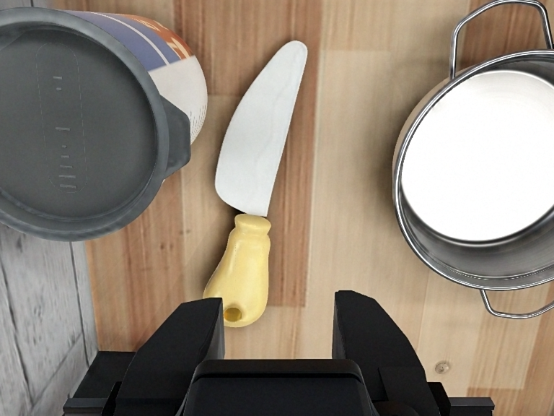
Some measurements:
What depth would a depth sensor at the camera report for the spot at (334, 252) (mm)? Estimated at 231 mm.
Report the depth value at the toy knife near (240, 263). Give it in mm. Somewhere near 215 mm.
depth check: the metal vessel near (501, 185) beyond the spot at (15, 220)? Yes
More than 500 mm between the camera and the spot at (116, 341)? No
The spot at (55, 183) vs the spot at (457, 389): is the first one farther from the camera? No
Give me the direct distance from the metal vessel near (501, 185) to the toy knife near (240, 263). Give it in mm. They're about 123 mm apart.
